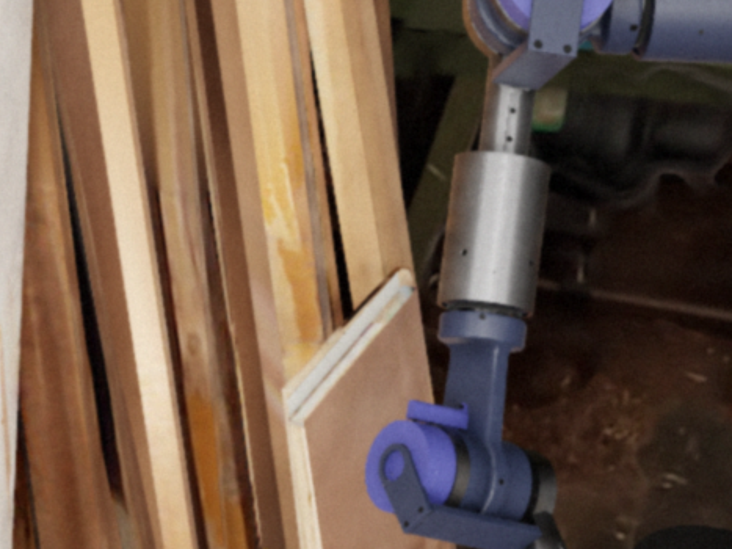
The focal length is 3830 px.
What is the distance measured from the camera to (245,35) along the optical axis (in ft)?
10.689

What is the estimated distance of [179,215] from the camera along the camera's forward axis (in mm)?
3385

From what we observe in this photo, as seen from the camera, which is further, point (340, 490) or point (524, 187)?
point (340, 490)

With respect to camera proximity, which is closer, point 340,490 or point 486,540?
point 486,540

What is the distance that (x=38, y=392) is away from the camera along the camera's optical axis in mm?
3398

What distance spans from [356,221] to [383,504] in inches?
22.12

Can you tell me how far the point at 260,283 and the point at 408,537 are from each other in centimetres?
28.2

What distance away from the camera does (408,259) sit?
3.634 metres

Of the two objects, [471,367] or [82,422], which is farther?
[82,422]

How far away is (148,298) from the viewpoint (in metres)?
3.143

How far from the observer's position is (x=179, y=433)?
3.234m

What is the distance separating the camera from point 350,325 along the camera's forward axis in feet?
11.293

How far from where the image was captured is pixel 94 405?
135.96 inches

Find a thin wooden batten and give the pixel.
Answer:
[151,361]

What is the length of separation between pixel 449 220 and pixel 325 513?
0.432m

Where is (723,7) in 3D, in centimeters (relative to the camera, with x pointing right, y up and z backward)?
(28.1, 21.0, -300.9)

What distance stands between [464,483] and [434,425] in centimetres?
5.5

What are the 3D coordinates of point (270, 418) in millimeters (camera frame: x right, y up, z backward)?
(-89, -134, -3564)
